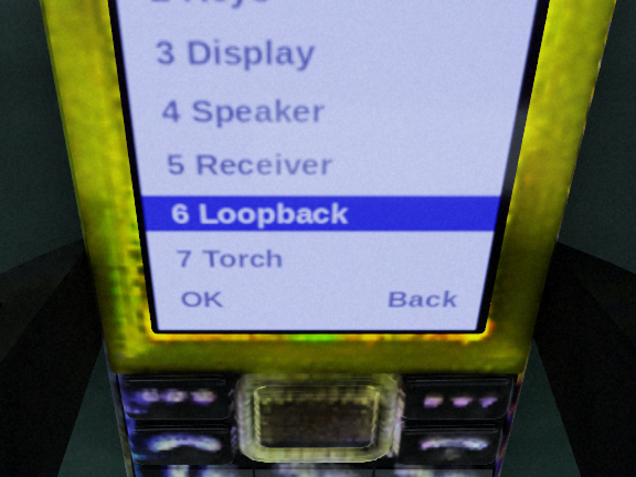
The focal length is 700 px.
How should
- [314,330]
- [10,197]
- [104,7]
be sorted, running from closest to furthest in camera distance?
[104,7], [314,330], [10,197]

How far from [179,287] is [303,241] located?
0.052ft

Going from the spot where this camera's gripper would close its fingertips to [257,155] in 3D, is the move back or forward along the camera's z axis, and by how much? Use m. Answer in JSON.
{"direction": "back", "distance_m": 0.021}

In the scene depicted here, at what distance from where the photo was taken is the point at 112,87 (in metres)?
0.07

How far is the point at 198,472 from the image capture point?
0.10 metres

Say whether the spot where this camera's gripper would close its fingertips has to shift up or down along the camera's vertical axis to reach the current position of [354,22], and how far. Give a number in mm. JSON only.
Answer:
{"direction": "up", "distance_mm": 29}

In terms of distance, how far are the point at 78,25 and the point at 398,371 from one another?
0.06 meters

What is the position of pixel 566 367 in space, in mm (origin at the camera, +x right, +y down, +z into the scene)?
(28, 15, 82)

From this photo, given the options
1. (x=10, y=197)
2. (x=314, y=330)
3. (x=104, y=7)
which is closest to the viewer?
(x=104, y=7)

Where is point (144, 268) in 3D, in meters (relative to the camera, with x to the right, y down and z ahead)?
(-0.020, 0.004, 0.081)

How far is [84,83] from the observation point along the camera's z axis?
0.225 feet

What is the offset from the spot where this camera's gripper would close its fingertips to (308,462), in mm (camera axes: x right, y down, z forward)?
(-1, 23, 5)

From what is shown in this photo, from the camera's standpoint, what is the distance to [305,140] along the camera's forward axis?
0.239 feet

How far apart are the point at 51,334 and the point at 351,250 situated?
0.111 ft

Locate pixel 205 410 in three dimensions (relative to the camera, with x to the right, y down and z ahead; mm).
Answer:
(-15, 23, 93)

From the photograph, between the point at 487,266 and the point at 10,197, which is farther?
the point at 10,197

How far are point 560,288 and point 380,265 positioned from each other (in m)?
0.02

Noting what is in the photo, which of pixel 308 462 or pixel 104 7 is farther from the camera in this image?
pixel 308 462

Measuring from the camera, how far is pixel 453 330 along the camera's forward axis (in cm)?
8.7

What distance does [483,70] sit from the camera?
70mm

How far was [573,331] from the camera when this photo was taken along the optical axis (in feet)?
0.26

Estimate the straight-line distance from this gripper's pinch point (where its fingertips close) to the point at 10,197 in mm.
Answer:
57

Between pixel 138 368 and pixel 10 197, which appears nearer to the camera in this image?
pixel 138 368

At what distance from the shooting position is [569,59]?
6.9 cm

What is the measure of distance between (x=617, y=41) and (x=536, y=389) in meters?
0.07

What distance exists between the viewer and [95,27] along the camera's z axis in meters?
0.07
